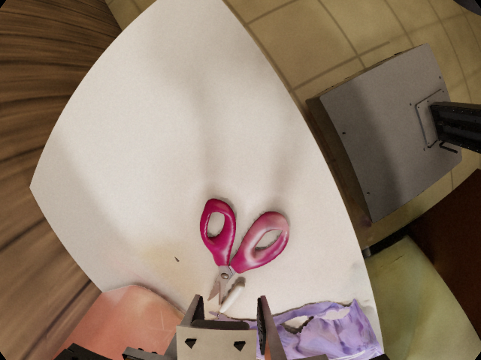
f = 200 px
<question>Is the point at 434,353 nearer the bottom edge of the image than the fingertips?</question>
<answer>yes</answer>
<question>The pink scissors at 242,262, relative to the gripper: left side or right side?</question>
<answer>right</answer>
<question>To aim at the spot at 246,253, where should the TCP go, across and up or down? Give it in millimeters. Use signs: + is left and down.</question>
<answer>(-14, -34)</answer>
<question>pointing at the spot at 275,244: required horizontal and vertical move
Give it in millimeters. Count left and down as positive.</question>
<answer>(-41, -44)</answer>
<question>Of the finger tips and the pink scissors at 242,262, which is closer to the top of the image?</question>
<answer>the pink scissors at 242,262</answer>
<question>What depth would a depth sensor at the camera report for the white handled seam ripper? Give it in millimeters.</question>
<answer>201</answer>
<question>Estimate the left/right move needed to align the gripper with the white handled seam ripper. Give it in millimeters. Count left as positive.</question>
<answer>-8</answer>
